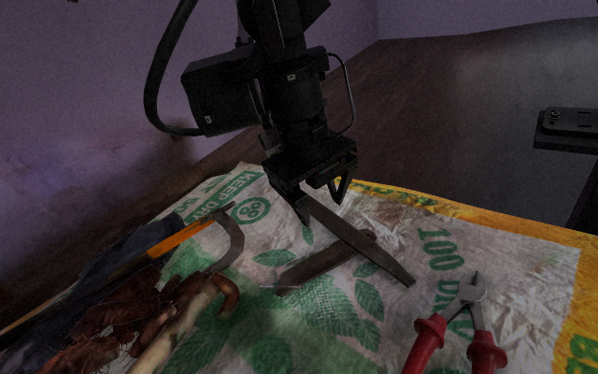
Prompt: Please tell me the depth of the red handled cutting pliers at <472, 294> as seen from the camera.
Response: Maybe 28.0 centimetres.

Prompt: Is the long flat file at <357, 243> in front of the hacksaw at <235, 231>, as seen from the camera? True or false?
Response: true

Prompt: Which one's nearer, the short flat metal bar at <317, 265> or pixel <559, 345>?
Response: It looks like pixel <559, 345> is nearer.

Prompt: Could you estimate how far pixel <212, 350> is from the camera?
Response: About 31.2 centimetres.

